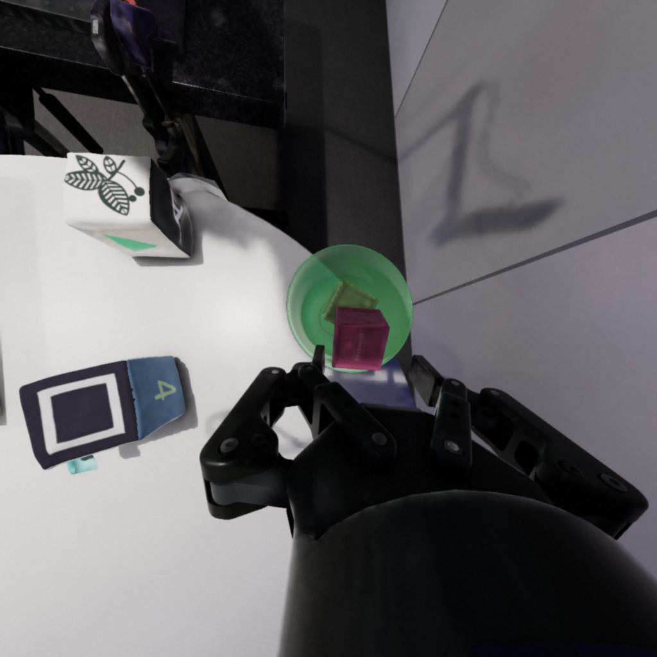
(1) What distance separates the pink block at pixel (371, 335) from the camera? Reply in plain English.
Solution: Somewhere near 202 mm.
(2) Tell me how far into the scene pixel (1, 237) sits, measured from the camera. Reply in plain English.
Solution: I'd say 243 mm.
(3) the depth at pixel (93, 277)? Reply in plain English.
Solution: Roughly 256 mm from the viewpoint.
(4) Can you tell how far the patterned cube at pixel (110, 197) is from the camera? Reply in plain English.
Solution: 197 mm, roughly.
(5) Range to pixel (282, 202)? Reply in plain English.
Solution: 1094 mm.
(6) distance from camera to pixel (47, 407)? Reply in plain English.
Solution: Its depth is about 169 mm.
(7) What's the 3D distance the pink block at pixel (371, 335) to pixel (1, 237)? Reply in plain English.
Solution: My estimate is 466 mm.
